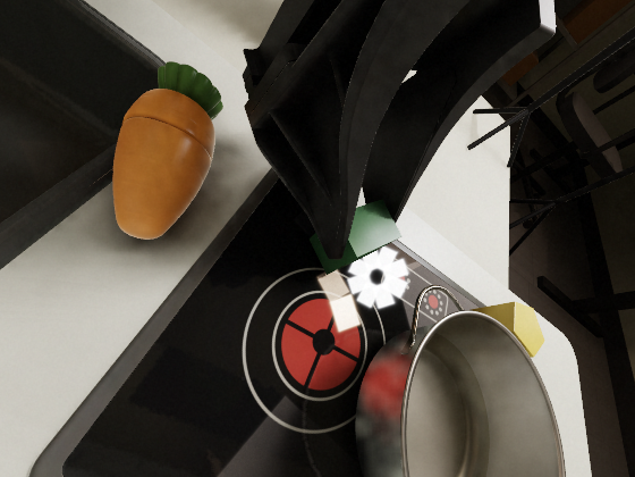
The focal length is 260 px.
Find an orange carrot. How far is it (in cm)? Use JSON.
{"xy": [147, 182], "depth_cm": 10.9}
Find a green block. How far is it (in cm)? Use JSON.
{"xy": [363, 235], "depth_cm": 14.4}
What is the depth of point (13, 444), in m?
0.089
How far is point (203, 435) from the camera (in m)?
0.113
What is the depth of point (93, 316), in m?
0.110
